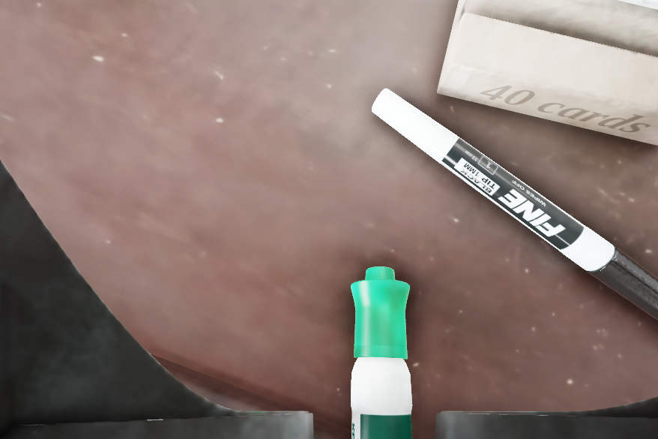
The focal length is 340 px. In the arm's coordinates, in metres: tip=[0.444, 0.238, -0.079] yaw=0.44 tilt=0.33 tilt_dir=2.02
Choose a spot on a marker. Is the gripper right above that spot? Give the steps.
Marker: pixel (524, 199)
Going straight down, the gripper lands at: (372, 419)
Offset right in the image: about 0.048 m
Offset up in the image: about 0.066 m
Image right, in the arm's axes = (cos(yaw), sin(yaw)) = (cos(0.44), sin(0.44)) = (0.905, 0.426)
Image up, in the arm's axes = (-sin(yaw), cos(yaw)) = (-0.426, 0.905)
Move = offset right * image right + offset up * image up = 0.048 * (0.905, 0.426) + 0.066 * (-0.426, 0.905) = (0.015, 0.080) m
Goal = tip + move = (0.444, 0.238) + (0.015, 0.080) = (0.459, 0.318) m
Distance to move = sqrt(0.015^2 + 0.080^2) = 0.081 m
Lined up (within 0.02 m)? 0.081 >= 0.02, so no
